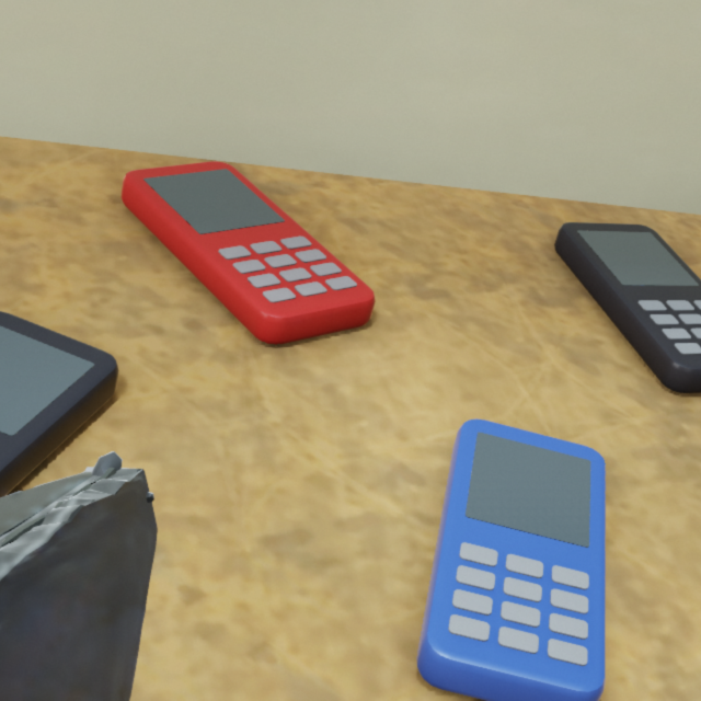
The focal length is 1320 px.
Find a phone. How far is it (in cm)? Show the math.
Location: (506, 573)
Edges: (434, 551), (605, 581)
Size in the image = sqrt((605 - 434)**2 + (581 - 551)**2) = 174 px
Actual size ~ 5.0 cm
Depth = focal length * actual size / size in the image = 1320 * 5.0 / 174 = 37.9 cm
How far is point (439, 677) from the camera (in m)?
0.342
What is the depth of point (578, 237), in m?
0.563
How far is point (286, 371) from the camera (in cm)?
45.1
